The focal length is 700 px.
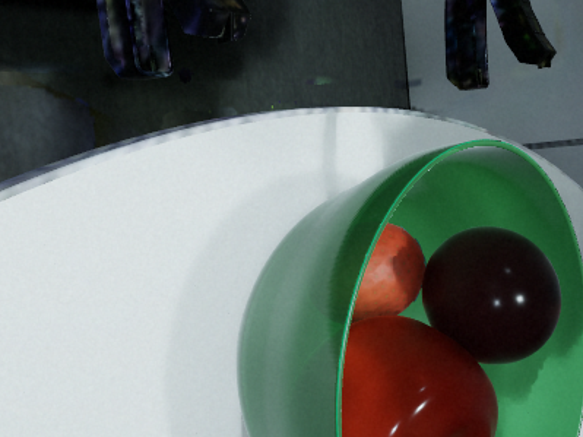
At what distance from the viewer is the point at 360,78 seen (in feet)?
4.631

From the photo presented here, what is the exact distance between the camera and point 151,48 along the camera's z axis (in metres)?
0.271

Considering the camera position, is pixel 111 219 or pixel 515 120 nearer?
pixel 111 219

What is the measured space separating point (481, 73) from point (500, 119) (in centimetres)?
97.4

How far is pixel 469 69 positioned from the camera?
0.425 metres

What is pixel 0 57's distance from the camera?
0.943m

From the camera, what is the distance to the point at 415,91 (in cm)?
149.4

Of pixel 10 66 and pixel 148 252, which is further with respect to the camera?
pixel 10 66

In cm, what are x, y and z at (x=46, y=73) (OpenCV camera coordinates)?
(-32.9, -19.4, 98.2)

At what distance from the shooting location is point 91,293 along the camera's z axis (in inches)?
8.79

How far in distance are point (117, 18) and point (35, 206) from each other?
0.300ft

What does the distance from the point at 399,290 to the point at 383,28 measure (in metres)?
1.286

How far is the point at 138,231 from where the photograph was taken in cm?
23.5

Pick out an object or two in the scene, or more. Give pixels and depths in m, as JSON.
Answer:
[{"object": "dark plum", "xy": [520, 285], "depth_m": 0.242}]

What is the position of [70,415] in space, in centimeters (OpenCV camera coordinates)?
(-6.7, 6.1, 21.8)

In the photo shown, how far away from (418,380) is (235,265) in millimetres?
82

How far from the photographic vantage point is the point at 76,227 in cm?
22.1

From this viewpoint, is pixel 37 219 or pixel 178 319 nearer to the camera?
pixel 37 219
